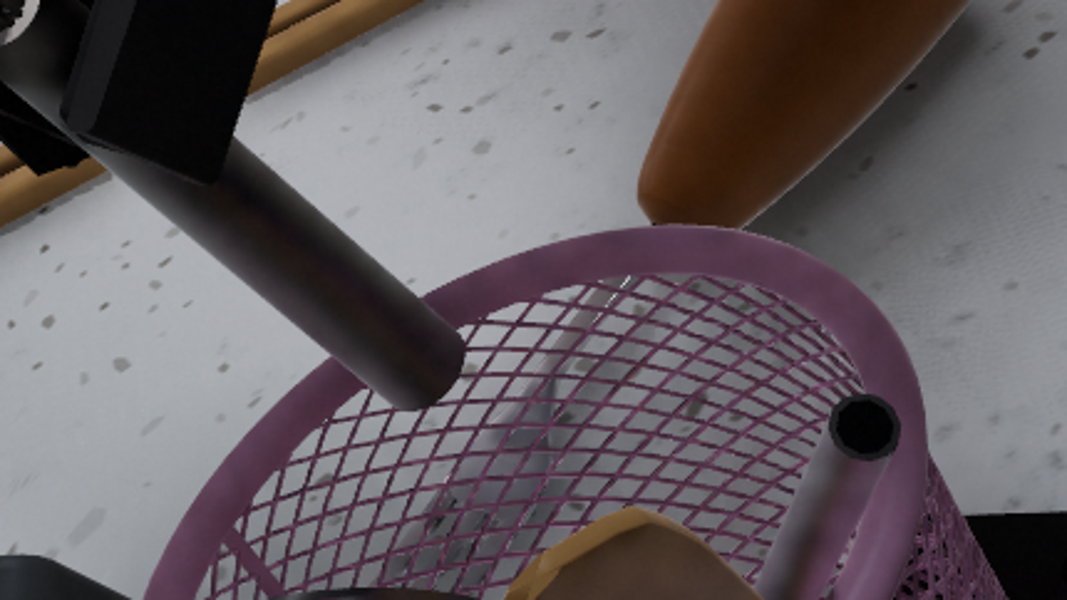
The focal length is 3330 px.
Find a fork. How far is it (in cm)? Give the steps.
Pixel: (795, 78)
Endpoints: (714, 4), (865, 118)
Apparent size = sqrt((865 - 714)^2 + (118 - 4)^2) = 189 px
Physical size: about 2.8 cm
Depth = focal length * physical size / apparent size = 3330 * 2.8 / 189 = 49.3 cm
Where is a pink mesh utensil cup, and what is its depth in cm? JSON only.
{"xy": [336, 385], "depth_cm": 35.6}
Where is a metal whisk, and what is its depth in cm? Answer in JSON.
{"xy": [303, 269], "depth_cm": 31.4}
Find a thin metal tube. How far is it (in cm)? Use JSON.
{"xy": [854, 430], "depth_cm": 26.1}
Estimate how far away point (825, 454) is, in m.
0.264
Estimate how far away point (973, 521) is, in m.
0.366
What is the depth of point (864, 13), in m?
0.482
